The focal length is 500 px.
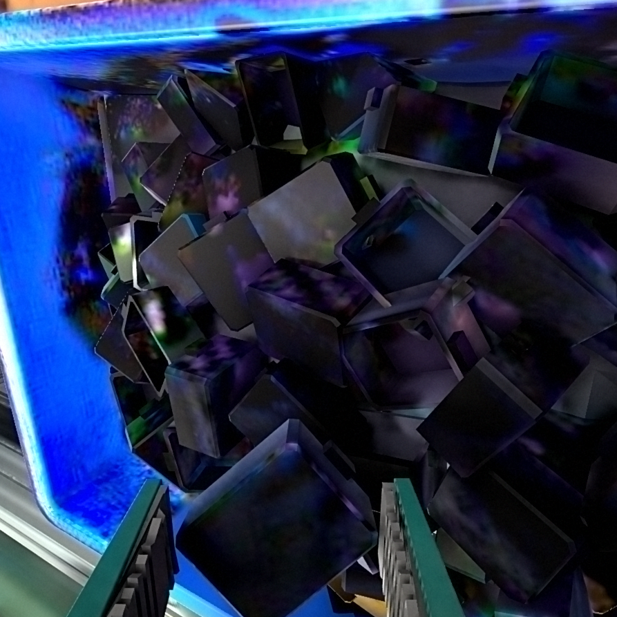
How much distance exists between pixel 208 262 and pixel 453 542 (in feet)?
0.458

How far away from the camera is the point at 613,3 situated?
127mm

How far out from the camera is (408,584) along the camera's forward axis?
9.8cm

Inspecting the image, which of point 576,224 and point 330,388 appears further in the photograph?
point 330,388

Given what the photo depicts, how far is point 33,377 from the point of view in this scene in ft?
1.176

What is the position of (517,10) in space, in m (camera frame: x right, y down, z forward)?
(0.057, -0.081, 0.138)

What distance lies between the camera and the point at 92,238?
1.211 ft

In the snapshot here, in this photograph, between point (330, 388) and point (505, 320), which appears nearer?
point (505, 320)

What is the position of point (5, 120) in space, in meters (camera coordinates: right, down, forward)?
(-0.186, -0.116, 0.309)

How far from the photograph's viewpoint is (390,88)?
15.7cm

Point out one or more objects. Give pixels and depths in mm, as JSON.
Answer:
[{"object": "black box", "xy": [289, 527], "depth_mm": 121}]

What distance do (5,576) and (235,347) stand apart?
82.0 cm

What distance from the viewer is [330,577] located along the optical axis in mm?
122

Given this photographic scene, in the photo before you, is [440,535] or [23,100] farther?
[23,100]

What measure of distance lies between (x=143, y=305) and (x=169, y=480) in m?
0.091

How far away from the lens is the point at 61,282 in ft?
1.176

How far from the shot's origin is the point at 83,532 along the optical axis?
36.9cm

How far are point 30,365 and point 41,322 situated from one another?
0.105 feet
